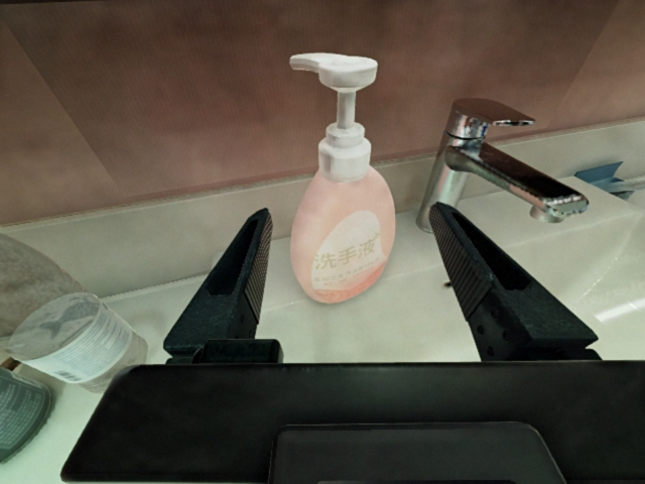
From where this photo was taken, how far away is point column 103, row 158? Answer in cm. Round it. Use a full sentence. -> The camera sees point column 103, row 158 at a depth of 24 cm.
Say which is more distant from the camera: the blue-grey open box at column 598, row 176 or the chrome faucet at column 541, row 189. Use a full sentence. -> Given the blue-grey open box at column 598, row 176 and the chrome faucet at column 541, row 189, the farther one from the lens is the blue-grey open box.
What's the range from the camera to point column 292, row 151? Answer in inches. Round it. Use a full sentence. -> Point column 292, row 151 appears at a camera distance of 11 in.
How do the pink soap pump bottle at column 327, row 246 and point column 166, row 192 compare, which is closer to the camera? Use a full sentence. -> Between the pink soap pump bottle at column 327, row 246 and point column 166, row 192, the one that comes first in depth is the pink soap pump bottle at column 327, row 246.
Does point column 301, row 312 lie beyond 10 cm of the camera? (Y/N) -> Y
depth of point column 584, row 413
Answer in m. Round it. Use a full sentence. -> Point column 584, row 413 appears at a camera distance of 0.04 m.
